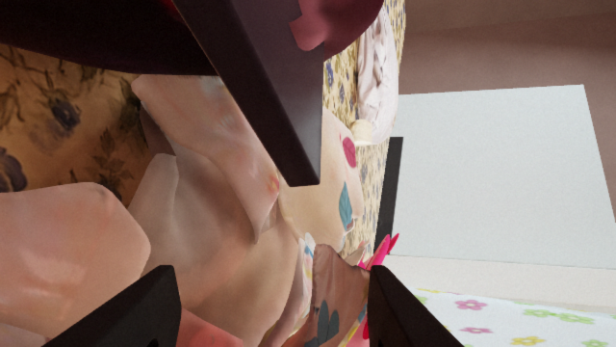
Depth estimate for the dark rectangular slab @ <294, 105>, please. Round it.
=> It's roughly 0.13 m from the lens.
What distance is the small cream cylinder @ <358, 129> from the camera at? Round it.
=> The small cream cylinder @ <358, 129> sits about 0.57 m away.
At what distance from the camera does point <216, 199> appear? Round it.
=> Around 0.23 m.
